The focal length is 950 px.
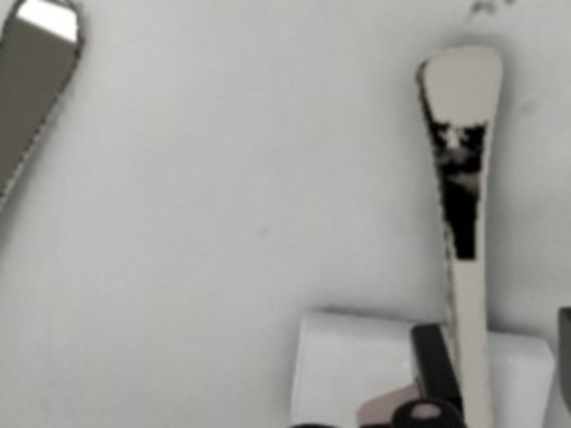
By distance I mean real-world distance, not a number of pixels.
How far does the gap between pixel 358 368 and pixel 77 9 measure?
12.1cm

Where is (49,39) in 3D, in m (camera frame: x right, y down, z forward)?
(-0.061, -0.045, 0.248)

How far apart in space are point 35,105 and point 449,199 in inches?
4.33

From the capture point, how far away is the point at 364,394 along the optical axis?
0.263 meters

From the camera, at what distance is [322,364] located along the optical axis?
0.845 ft

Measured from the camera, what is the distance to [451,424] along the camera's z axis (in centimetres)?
15.5

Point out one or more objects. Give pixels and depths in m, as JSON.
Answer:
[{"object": "silver knife", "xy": [465, 127], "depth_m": 0.234}]

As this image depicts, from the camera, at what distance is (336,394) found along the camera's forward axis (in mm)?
261

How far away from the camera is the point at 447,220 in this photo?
240 millimetres

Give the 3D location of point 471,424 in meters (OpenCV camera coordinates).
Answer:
(0.051, 0.057, 0.257)

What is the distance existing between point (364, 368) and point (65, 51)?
116 mm

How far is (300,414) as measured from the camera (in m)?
0.262

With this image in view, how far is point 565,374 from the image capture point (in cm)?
20.0

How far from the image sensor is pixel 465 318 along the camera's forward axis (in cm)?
24.8
